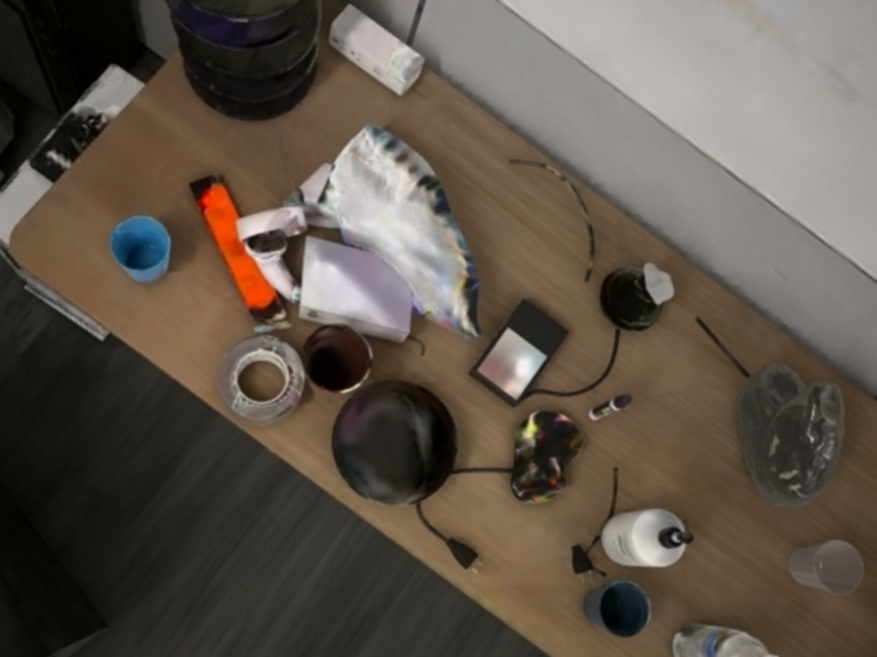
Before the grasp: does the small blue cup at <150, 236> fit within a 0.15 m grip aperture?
yes
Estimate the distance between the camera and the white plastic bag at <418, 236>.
1.2 m
